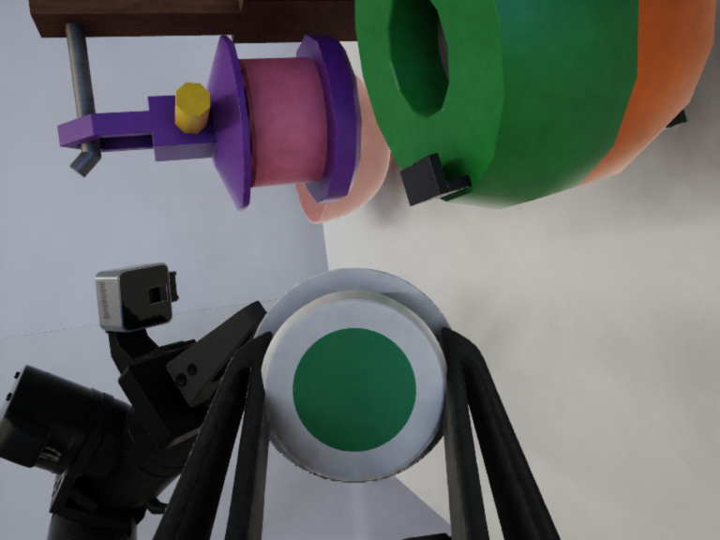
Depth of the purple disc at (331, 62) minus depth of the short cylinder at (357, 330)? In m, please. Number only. 0.231
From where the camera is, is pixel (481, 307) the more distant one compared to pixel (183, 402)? Yes.
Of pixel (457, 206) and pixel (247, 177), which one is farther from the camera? pixel (457, 206)
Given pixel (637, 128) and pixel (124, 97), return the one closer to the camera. pixel (637, 128)
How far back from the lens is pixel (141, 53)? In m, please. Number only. 0.786
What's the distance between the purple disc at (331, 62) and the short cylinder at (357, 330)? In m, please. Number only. 0.265
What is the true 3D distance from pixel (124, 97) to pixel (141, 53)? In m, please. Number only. 0.060
